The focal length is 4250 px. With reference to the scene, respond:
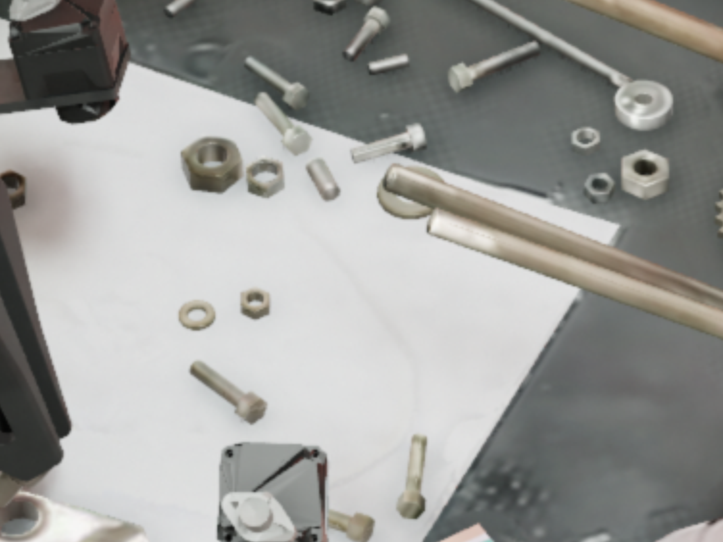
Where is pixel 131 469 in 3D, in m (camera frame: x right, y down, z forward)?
(-0.071, 0.062, 1.315)

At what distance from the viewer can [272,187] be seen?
4.573ft

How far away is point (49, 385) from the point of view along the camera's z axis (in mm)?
1204

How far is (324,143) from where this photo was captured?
141.3cm

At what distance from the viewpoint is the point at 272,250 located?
1379 millimetres

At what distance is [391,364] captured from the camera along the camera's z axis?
4.406 ft

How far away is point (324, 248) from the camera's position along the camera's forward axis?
1379mm

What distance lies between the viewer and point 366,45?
144.3 cm

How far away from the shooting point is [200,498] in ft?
4.285

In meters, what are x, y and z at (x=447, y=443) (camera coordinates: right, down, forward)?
(0.027, 0.053, 1.319)

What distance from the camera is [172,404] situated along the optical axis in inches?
52.50
